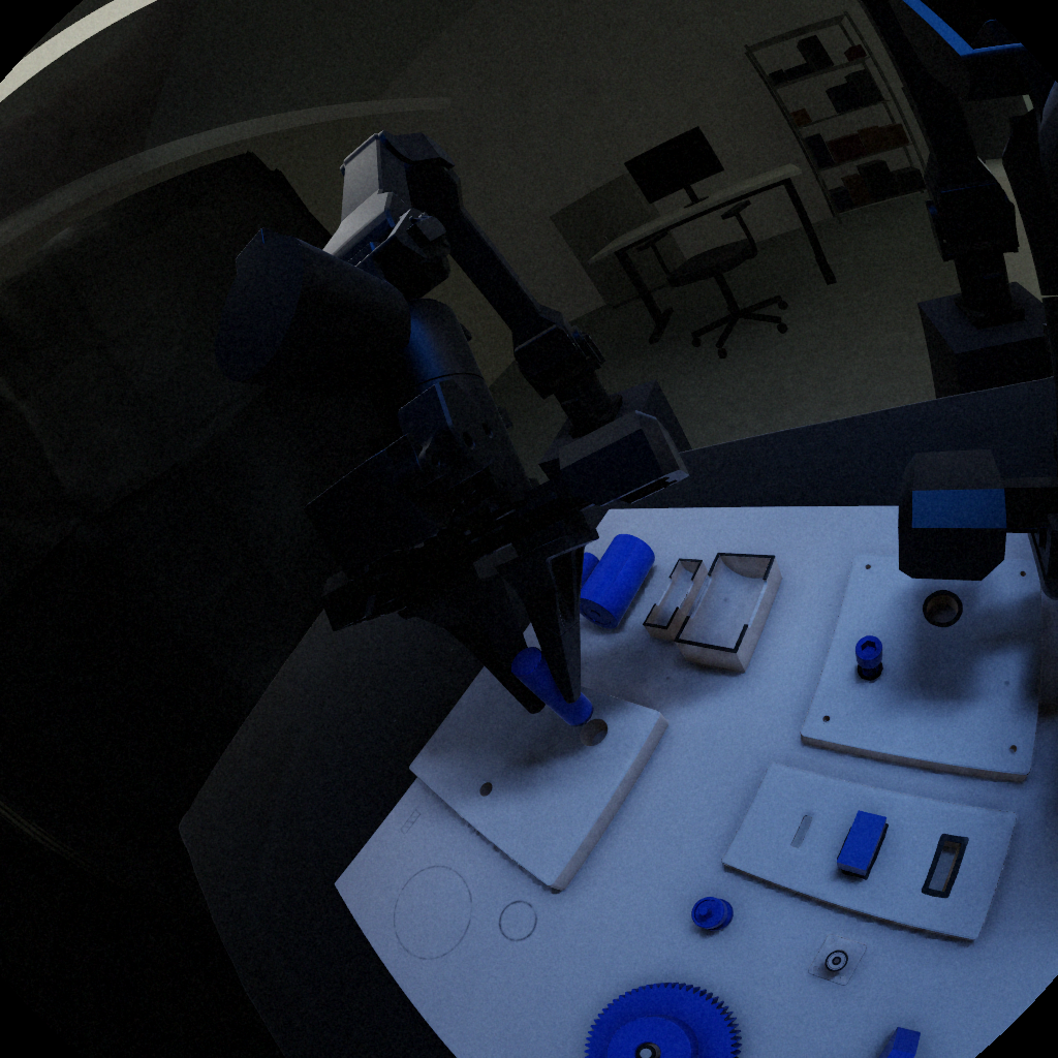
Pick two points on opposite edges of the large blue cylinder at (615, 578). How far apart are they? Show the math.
Physical size: about 6.5 cm
Edge pixels: (591, 621), (639, 538)
Size in pixels = sqrt((639 - 591)^2 + (621 - 538)^2) = 96 px
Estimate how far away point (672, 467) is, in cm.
16.0
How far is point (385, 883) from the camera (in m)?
0.239
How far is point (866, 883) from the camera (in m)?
0.110
